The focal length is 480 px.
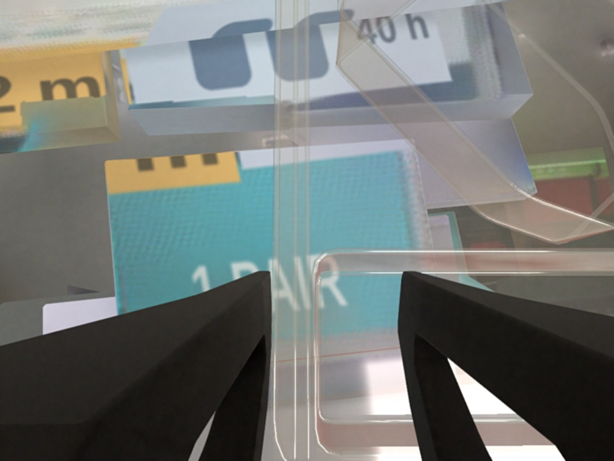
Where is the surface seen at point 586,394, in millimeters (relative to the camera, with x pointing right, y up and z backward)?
(22, -13, -37)

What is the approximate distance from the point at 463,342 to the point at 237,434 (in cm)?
3.9

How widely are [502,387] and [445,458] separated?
1.13 inches

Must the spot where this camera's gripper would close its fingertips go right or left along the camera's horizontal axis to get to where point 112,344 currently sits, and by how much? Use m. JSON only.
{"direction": "left", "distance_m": 0.021}

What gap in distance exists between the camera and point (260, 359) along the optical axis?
0.09 m

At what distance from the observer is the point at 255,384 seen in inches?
3.26

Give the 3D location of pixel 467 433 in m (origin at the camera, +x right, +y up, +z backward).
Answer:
(0.026, -0.032, -0.077)

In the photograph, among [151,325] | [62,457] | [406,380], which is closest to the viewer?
[62,457]

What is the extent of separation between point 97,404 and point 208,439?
0.06 metres

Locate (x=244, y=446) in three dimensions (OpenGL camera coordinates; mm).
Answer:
(-10, -34, -75)

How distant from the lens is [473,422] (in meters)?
0.08

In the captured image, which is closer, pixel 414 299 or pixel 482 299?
pixel 482 299

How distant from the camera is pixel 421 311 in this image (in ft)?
0.27

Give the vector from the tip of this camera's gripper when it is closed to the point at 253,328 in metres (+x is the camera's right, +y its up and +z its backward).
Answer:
(-0.014, 0.000, 0.029)

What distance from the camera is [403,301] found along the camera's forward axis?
9.6 cm

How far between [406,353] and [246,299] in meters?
0.04

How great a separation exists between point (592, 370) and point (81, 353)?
0.126ft

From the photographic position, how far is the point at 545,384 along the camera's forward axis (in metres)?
0.04

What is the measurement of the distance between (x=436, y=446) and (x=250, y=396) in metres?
0.03

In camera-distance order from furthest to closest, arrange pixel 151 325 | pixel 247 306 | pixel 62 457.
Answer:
pixel 247 306
pixel 151 325
pixel 62 457

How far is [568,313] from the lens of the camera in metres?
0.05

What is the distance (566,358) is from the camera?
4.0cm

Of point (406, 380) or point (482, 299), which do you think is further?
point (406, 380)

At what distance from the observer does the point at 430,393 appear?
82 millimetres

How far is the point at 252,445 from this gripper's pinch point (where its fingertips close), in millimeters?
34
